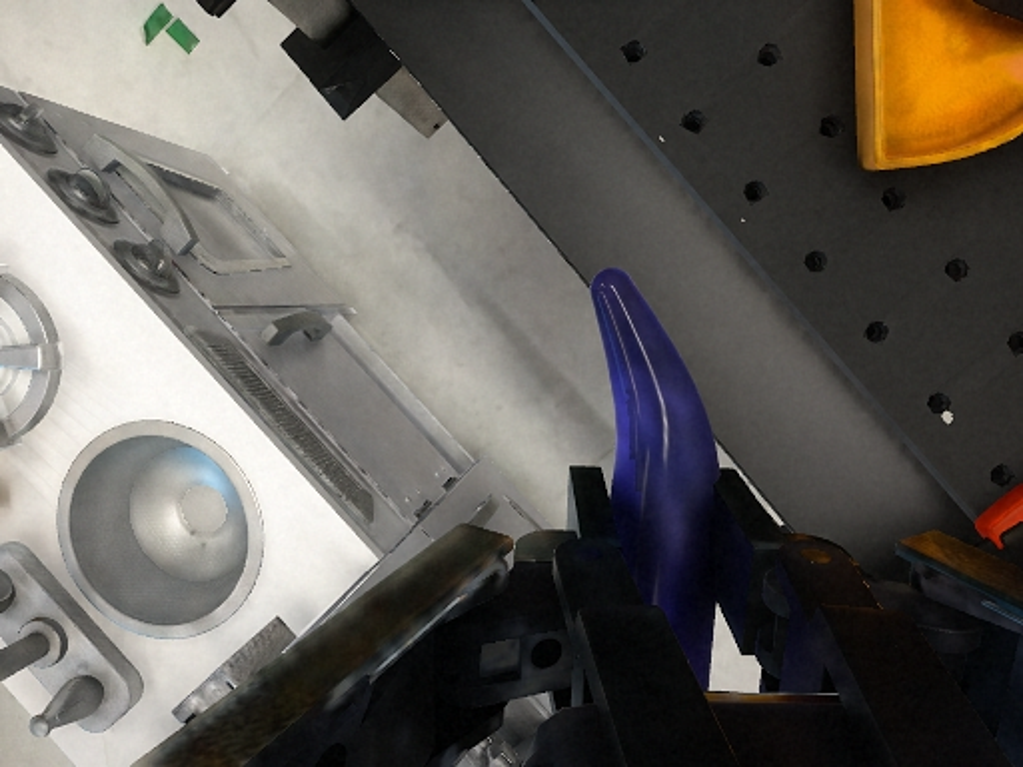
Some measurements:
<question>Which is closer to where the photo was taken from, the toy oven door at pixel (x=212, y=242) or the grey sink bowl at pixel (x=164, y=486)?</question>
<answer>the grey sink bowl</answer>
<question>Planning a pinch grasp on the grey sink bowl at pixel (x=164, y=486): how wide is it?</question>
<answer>roughly 0.163 metres</answer>
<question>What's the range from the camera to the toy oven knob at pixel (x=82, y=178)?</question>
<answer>roughly 0.603 metres</answer>
